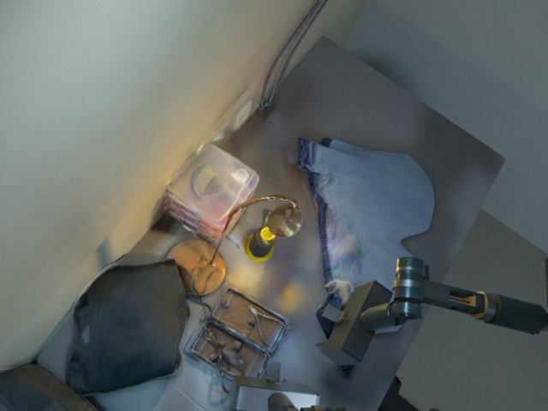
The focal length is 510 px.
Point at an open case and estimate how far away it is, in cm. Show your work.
Position in the image: (239, 341)
Edges: (208, 321), (270, 352)
Apparent span = √((270 - 208)² + (352 - 321)²) = 69 px
Physical span ≈ 15.2 cm
Depth = focal length · physical span / apparent span = 510 · 15.2 / 69 = 112.3 cm
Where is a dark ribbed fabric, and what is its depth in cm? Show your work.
Position in the image: (157, 312)
Edges: (117, 265), (134, 385)
Apparent span = √((134 - 117)² + (385 - 265)²) = 121 px
Physical span ≈ 24.9 cm
Depth = focal length · physical span / apparent span = 510 · 24.9 / 121 = 105.0 cm
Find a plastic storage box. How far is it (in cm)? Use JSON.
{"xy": [213, 199], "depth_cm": 112.3}
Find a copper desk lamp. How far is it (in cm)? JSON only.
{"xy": [283, 216], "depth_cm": 99.4}
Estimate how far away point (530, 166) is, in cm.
200.1
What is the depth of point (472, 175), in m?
1.461
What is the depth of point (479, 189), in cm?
144.6
